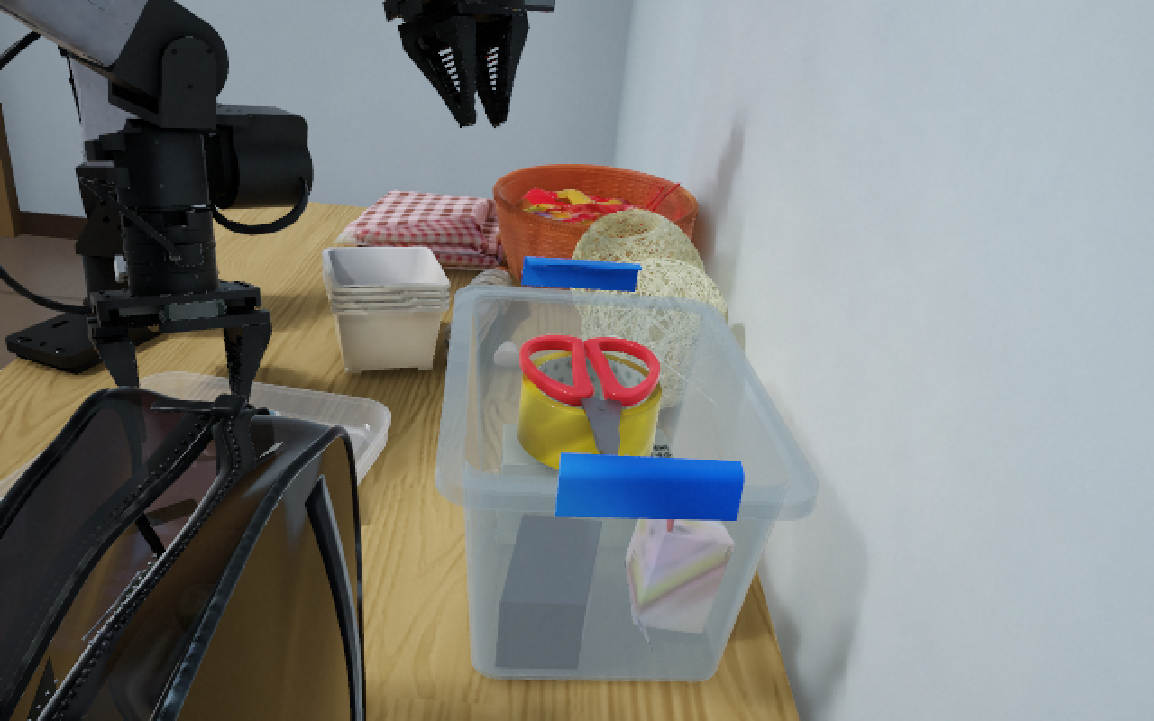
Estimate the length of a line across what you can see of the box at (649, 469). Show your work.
Actual size ~ 18.2 cm
Edges: (436, 466), (814, 472)
Size in the image = sqrt((814 - 436)**2 + (472 - 466)**2) = 378 px
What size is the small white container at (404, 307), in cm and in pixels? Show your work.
Actual size ~ 9.4 cm
Edges: (331, 310), (445, 310)
Size in the image = 445 - 331 = 114 px
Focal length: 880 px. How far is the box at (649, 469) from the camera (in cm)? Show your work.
Depth = focal length * actual size / size in the image = 880 * 18.2 / 378 = 42.4 cm
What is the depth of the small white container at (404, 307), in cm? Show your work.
Depth = focal length * actual size / size in the image = 880 * 9.4 / 114 = 72.6 cm
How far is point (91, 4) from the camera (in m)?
0.50
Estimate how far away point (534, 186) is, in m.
1.11
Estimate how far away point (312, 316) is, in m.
0.87
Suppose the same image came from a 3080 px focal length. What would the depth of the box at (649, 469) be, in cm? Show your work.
Depth = focal length * actual size / size in the image = 3080 * 18.2 / 378 = 148.3 cm
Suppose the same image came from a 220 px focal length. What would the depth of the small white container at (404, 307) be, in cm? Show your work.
Depth = focal length * actual size / size in the image = 220 * 9.4 / 114 = 18.1 cm
